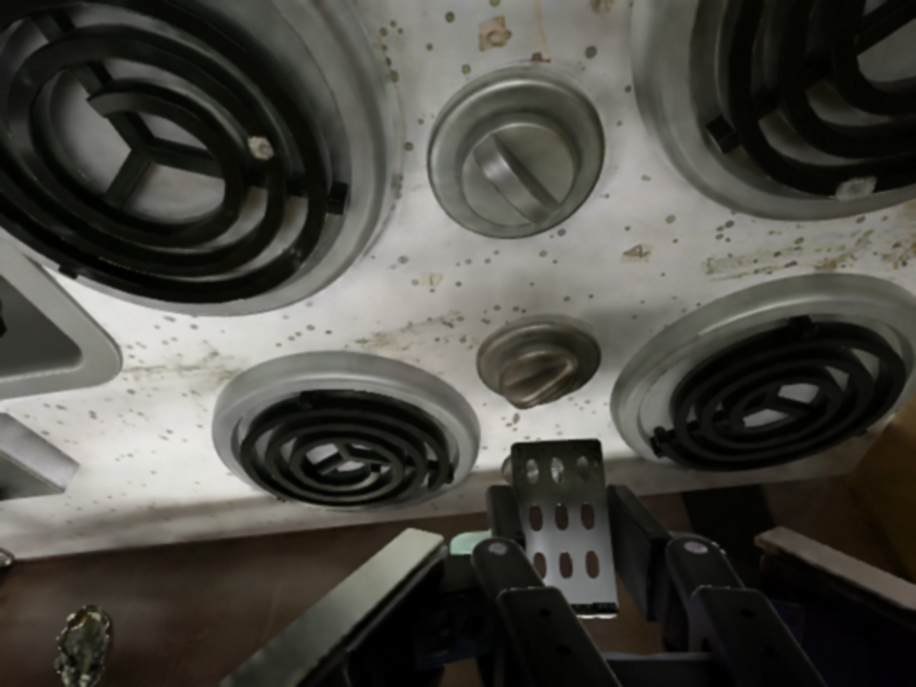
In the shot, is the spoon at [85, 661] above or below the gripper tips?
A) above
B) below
B) below
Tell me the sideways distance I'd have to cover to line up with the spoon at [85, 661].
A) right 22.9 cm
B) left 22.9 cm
B) left 22.9 cm
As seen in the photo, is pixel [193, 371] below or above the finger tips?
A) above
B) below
A) above
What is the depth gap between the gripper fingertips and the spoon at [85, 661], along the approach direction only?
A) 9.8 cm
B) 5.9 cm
A) 9.8 cm
